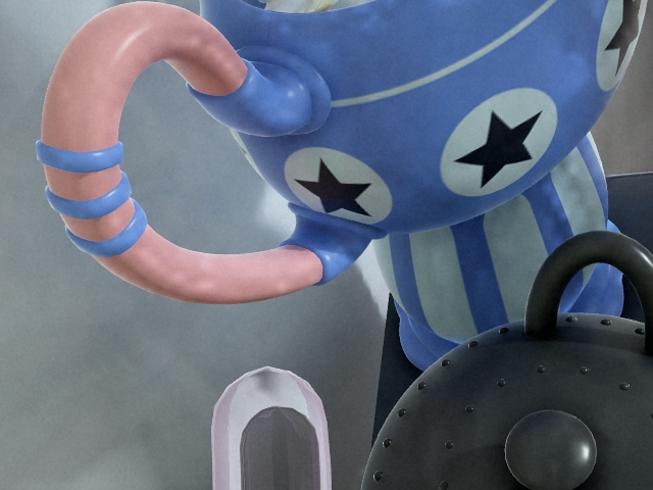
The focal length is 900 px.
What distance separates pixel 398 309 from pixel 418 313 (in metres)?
0.067

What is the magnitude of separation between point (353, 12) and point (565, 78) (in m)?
0.068

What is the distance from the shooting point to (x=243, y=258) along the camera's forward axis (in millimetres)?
263

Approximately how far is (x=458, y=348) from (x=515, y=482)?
0.187 ft

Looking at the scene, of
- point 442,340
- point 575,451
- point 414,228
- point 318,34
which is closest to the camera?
point 575,451

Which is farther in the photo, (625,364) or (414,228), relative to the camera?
(414,228)

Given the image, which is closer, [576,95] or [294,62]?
[294,62]

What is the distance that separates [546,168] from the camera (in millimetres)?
291

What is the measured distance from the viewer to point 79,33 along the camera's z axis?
201 millimetres

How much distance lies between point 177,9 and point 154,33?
0.037ft

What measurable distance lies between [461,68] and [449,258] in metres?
0.120

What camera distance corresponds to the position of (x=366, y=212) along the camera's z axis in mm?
281

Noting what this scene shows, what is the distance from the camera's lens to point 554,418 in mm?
224

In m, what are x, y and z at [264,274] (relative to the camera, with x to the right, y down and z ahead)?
(-0.018, 0.009, 0.263)

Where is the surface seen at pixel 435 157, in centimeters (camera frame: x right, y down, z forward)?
(3.1, -2.5, 26.0)

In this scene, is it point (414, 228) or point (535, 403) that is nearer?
point (535, 403)

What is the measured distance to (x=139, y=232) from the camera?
213mm

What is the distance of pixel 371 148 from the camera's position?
25.8 centimetres

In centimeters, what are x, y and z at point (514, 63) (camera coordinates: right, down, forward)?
(5.2, -5.0, 25.0)

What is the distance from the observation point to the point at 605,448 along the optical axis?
229mm

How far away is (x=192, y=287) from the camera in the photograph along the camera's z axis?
0.237 metres

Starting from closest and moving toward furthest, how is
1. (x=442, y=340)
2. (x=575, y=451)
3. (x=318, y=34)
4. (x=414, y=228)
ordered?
1. (x=575, y=451)
2. (x=318, y=34)
3. (x=414, y=228)
4. (x=442, y=340)

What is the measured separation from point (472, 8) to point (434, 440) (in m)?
0.117
